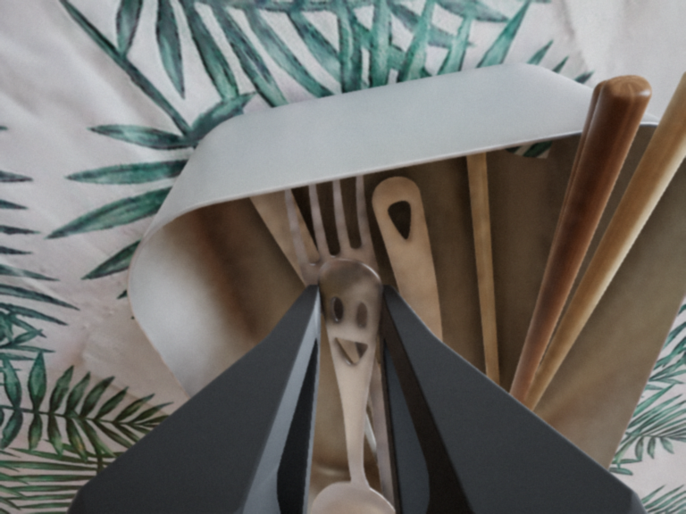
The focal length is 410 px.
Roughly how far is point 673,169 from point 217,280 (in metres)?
0.12

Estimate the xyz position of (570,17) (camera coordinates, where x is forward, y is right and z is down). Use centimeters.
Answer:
(11.2, 6.2, -6.5)

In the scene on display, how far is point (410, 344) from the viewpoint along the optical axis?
0.08 meters

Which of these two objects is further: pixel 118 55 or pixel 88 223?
pixel 88 223

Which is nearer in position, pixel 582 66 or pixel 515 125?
pixel 515 125

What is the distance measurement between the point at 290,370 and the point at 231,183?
3.6 centimetres

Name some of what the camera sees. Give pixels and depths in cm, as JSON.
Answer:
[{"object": "steel fork", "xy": [305, 265], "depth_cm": 14.1}, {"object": "beige spoon", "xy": [405, 252], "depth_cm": 13.4}, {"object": "light wooden chopstick", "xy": [479, 160], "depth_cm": 12.6}, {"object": "brown wooden chopstick", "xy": [586, 195], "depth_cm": 6.7}, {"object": "steel spoon", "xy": [347, 495], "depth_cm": 18.5}]

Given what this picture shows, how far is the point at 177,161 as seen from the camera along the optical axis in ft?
0.42

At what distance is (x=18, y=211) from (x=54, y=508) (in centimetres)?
21.5

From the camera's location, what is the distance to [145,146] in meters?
0.12

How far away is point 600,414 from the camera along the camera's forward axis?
0.474 feet

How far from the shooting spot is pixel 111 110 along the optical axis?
117 mm

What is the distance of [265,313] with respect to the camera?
0.546ft

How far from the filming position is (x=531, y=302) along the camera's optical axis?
0.17 m

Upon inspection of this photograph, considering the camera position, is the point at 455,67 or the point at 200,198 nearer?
the point at 200,198

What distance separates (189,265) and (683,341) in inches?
9.02

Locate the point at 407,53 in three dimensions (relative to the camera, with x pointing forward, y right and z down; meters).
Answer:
(0.114, 0.018, -0.056)

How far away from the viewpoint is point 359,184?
129mm
